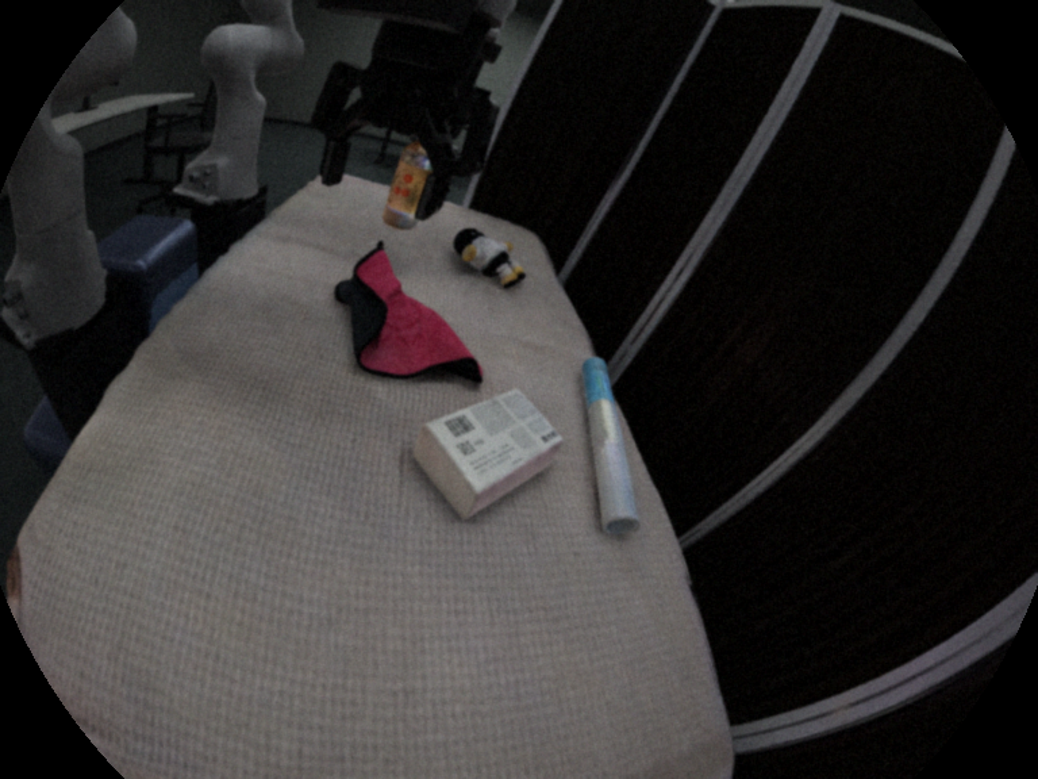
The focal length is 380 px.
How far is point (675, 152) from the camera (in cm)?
87.8
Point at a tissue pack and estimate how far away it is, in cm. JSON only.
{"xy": [464, 446], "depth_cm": 36.2}
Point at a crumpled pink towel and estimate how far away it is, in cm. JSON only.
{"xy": [392, 346], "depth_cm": 48.8}
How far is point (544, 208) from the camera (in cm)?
119.3
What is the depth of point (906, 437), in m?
0.339
